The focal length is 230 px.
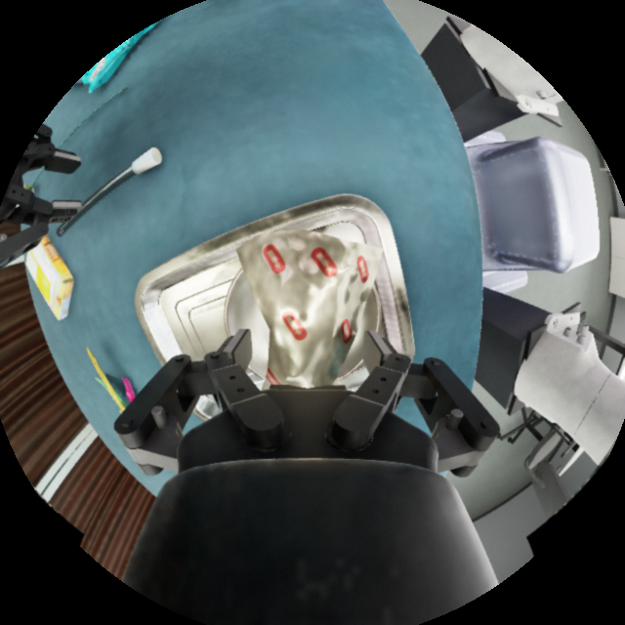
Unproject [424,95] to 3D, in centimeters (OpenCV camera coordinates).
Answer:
(11.5, -22.4, 13.6)

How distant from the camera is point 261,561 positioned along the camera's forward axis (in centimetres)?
1.3

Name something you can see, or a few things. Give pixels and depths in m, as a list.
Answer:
- colourful feather shuttlecock (115,395): 0.195 m
- stick (110,187): 0.142 m
- yellow packet (62,282): 0.159 m

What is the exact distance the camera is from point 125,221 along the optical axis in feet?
0.55

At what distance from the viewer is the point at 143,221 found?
0.555 ft

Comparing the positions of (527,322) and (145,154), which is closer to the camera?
(145,154)

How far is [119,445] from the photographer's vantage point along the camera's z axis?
274 millimetres

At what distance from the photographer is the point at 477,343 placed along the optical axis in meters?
0.22

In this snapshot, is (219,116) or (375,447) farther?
(219,116)

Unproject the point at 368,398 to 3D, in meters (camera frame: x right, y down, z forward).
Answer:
(0.019, 0.029, 0.071)

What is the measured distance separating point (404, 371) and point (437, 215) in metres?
0.16

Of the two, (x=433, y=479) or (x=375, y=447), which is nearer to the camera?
(x=433, y=479)

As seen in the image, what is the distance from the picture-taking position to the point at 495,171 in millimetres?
240

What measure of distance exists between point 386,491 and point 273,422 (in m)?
0.04

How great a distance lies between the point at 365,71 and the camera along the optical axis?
0.425ft

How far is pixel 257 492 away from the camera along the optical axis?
0.02 meters

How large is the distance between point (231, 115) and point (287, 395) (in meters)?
0.23

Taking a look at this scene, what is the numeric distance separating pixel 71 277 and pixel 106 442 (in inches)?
13.76
